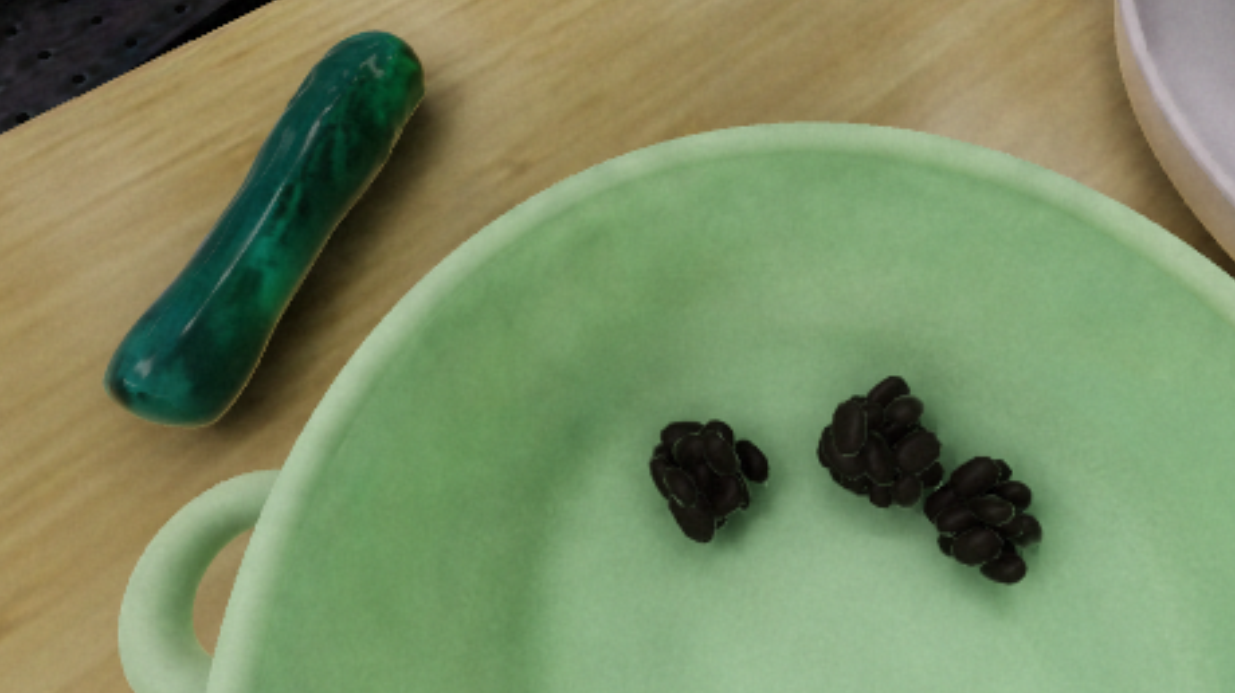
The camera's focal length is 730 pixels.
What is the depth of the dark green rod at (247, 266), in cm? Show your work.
True size: about 10.3 cm
Edges: (145, 421), (400, 37)
Apparent size = sqrt((400 - 145)^2 + (421 - 37)^2) = 461 px
Depth = focal length * true size / apparent size = 730 * 10.3 / 461 = 16.3 cm
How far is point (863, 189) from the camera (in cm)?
13.5
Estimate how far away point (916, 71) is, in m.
0.206
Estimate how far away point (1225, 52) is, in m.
0.202
